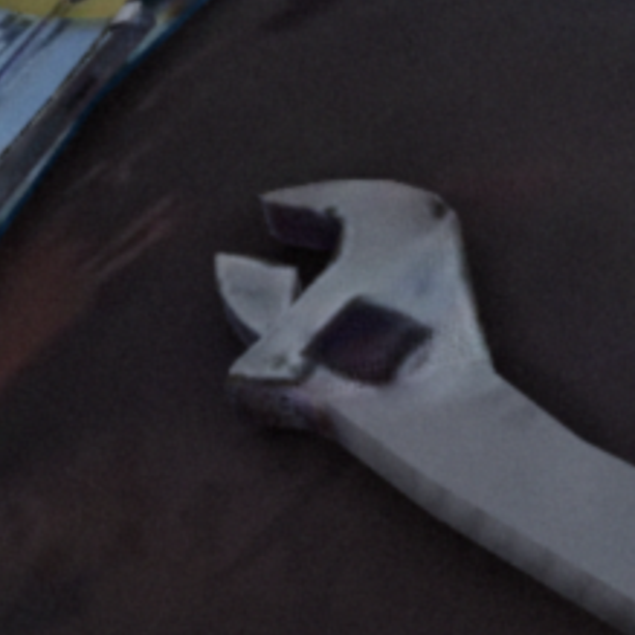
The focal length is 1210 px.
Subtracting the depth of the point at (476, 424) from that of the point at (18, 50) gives 0.105 m.
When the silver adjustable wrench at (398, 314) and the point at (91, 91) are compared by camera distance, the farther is the point at (91, 91).
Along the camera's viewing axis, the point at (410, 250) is 0.211 m out.
